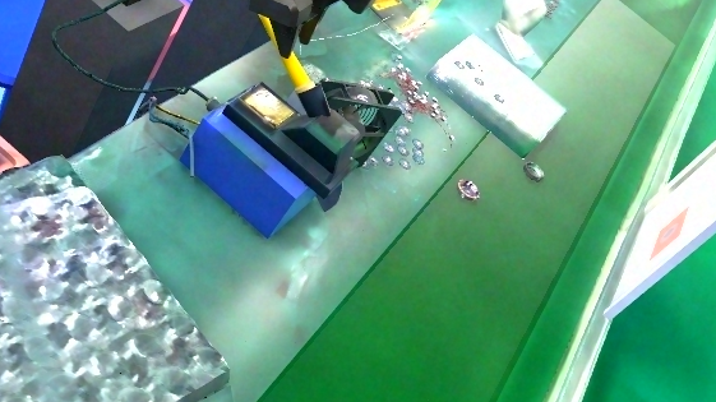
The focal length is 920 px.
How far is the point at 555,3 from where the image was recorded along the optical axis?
2.136 m

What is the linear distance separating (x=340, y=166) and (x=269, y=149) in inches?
3.45

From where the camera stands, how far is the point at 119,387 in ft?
2.888

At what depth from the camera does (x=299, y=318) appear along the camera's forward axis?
43.08 inches

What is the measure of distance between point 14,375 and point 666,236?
932mm

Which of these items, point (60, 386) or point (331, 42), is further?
point (331, 42)

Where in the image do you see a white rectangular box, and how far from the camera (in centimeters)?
(536, 120), 163.8 centimeters

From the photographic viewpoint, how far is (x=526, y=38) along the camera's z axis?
1.938 m

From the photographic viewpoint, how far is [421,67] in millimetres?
1637

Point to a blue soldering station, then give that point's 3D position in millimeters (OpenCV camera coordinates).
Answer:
(275, 203), at (-101, 3, 1114)

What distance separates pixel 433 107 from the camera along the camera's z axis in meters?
1.559

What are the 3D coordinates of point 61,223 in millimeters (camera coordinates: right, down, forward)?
(-316, 25, 970)

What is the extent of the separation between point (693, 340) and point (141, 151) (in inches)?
36.63

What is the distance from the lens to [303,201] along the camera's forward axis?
1168 millimetres

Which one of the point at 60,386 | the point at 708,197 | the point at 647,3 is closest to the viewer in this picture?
the point at 60,386

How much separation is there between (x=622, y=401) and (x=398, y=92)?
59.8 centimetres

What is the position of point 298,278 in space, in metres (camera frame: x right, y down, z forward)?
(-0.074, 0.096, 1.136)

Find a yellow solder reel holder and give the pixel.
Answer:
(384, 9)

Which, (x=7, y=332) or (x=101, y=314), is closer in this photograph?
(x=7, y=332)

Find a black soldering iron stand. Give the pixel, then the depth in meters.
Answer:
[280,126], 1.130 meters

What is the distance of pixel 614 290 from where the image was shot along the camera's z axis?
138.3 centimetres
